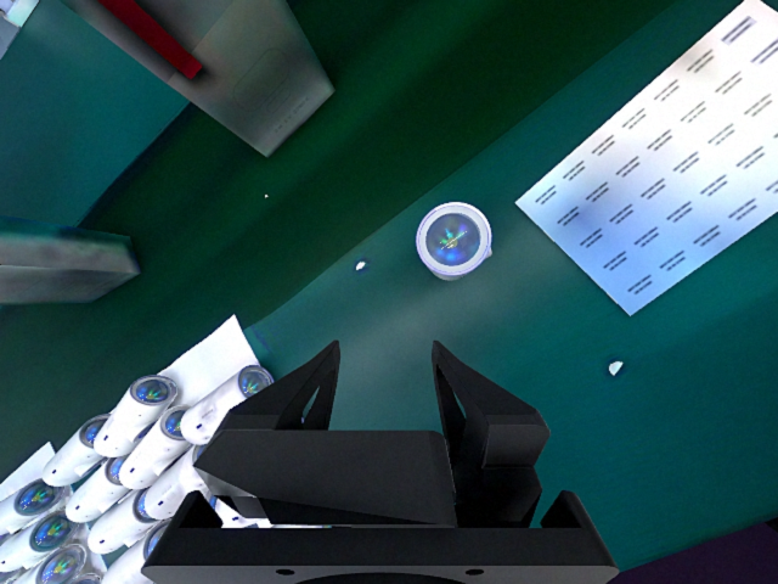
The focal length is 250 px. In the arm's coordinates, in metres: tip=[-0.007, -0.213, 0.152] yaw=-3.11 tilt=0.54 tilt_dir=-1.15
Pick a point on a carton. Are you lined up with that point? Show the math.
Carton: at (44, 271)
Going straight down, the gripper lands at: (410, 323)
Gap right in the image ~ -0.396 m
Gap up in the image ~ 0.057 m
Image right, in the arm's axes = (cos(yaw), sin(yaw)) = (cos(-3.11), sin(-3.11)) = (-1.000, -0.032)
Image up, in the arm's axes = (-sin(yaw), cos(yaw)) = (0.032, -1.000)
Move = gap right * image right + gap up * image up = -0.396 * (-1.000, -0.032) + 0.057 * (0.032, -1.000) = (0.398, -0.044) m
New position = tip + move = (-0.007, -0.213) + (0.398, -0.044) = (0.391, -0.257) m
Length of the move = sqrt(0.398**2 + (-0.044)**2) = 0.400 m
Lined up (within 0.02 m)? 0.400 >= 0.02, so no
